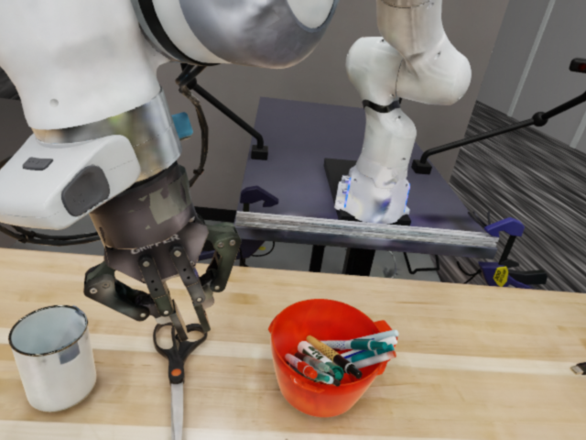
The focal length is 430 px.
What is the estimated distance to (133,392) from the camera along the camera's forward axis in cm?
51.2

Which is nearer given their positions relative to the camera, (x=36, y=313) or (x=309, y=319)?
(x=36, y=313)

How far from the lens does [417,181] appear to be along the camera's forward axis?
1284 mm

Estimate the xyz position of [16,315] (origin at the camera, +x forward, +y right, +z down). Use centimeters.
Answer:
(59.8, -38.0, 13.1)

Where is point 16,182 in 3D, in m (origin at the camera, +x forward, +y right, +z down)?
(0.254, -0.161, -0.022)

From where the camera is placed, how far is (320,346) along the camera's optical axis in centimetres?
53.8

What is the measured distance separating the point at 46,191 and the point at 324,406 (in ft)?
1.214

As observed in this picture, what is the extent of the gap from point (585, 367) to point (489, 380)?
0.157 m

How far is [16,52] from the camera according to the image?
0.771 ft

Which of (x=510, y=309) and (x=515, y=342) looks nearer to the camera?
(x=515, y=342)

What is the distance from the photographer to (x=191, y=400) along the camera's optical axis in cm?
51.2

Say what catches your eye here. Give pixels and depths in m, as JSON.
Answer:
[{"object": "scissors", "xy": [176, 364], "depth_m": 0.537}, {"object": "white mug", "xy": [51, 363], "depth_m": 0.439}]

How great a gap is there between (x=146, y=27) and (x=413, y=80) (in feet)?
2.093

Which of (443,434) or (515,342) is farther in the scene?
(515,342)

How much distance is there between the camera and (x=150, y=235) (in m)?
0.313

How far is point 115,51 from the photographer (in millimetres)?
255

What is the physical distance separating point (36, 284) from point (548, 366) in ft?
2.535

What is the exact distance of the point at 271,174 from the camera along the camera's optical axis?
47.76 inches
